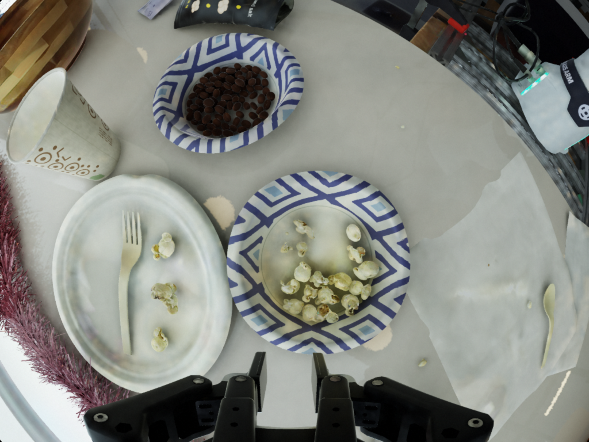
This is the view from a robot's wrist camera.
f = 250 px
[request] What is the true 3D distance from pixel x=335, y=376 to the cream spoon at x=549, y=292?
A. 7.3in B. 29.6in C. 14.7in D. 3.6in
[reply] C
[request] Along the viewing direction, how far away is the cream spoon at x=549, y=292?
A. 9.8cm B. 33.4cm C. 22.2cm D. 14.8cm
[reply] C
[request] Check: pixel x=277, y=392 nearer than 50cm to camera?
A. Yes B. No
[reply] A
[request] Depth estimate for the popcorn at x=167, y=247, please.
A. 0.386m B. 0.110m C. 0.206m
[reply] C
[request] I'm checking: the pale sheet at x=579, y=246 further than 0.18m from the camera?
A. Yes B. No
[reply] A
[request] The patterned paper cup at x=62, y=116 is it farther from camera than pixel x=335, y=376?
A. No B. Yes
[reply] B
